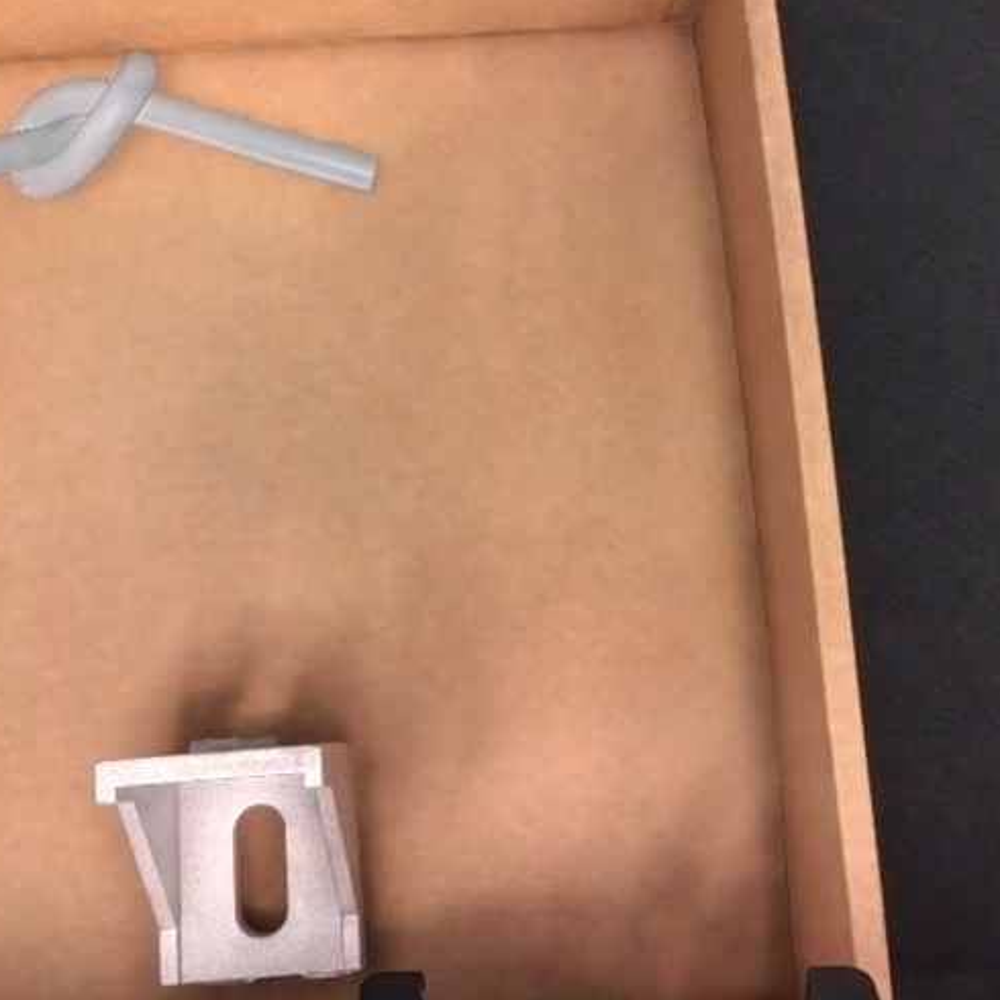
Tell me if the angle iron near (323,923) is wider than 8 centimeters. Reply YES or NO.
NO

